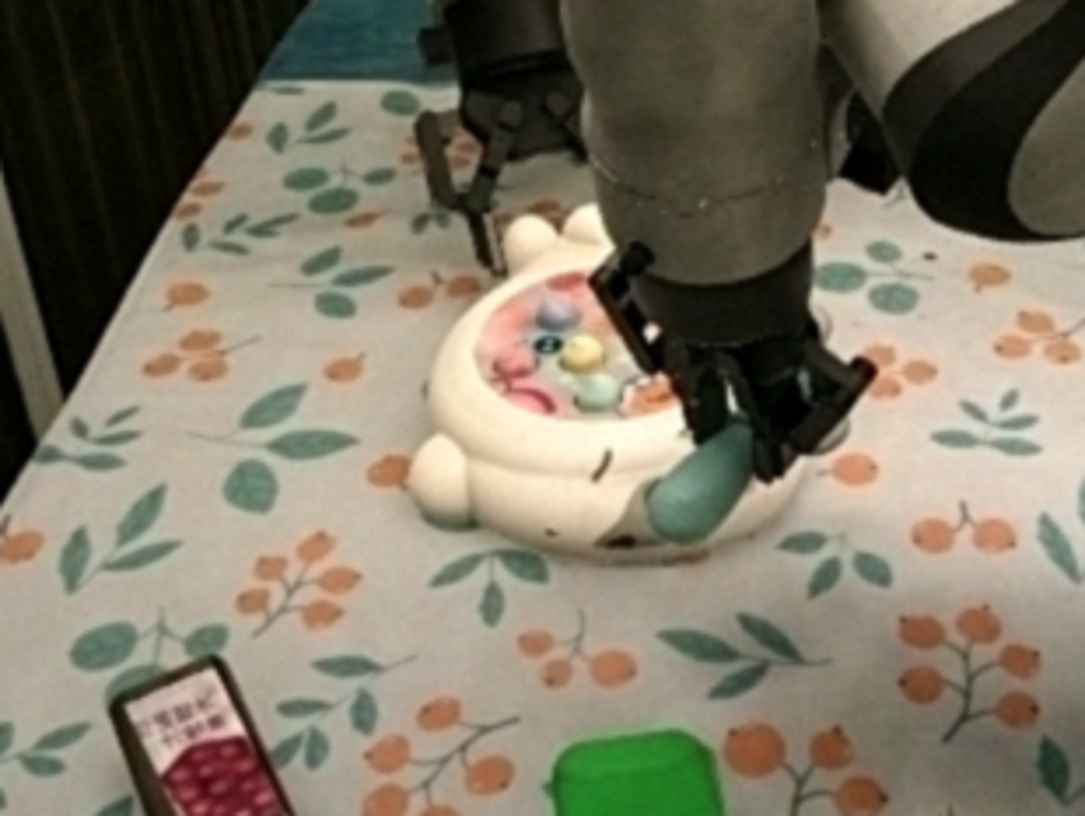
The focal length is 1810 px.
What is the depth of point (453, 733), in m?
0.80
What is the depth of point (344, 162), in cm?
126.7
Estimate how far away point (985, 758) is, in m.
0.77
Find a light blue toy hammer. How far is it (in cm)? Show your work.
Pixel: (684, 516)
Endpoints: (684, 459), (734, 509)
Size in pixels = √((734 − 684)² + (509 − 459)²) = 71 px
Physical size ≈ 3.1 cm
Distance = focal length × physical size / size in pixels = 1810 × 3.1 / 71 = 79.0 cm
